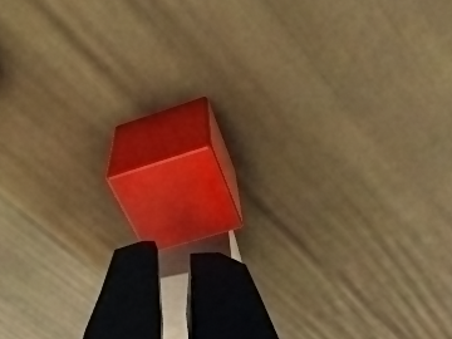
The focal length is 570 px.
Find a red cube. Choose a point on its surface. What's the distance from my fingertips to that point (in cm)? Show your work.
Where the fingertips would meet: at (174, 276), depth: about 13.5 cm
Red cube: at (180, 177), depth: about 14.6 cm
Ahead = object depth - fingertip depth = 14.6 - 13.5 = 1.1 cm
Right of the fingertips: about 0.1 cm
Down from the fingertips: about -2.4 cm
Total distance = sqrt(ahead^2 + right^2 + down^2) = sqrt(1.1^2 + 0.1^2 + (-2.4)^2) = 2.6 cm
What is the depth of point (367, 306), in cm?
21.3
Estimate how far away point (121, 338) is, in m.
0.102
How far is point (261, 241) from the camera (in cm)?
19.5
